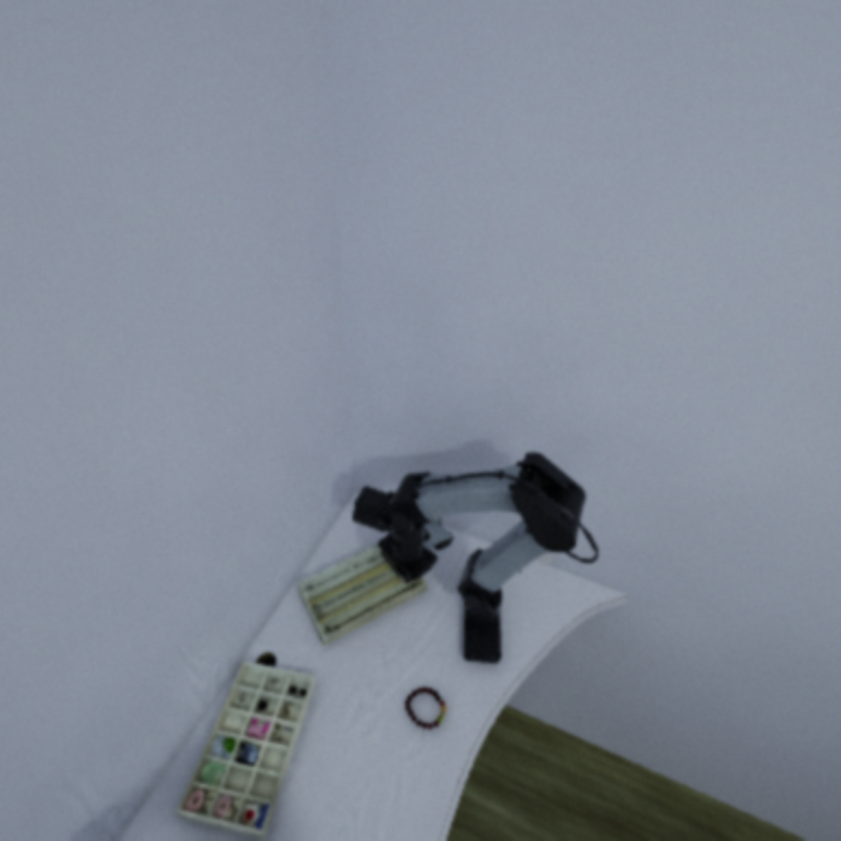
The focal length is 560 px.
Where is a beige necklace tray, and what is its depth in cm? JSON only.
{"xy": [323, 594], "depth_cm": 111.5}
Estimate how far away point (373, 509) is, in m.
0.970
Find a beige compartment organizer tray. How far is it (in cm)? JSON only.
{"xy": [270, 756], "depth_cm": 90.4}
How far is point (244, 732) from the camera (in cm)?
91.9
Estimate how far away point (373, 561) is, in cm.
117.6
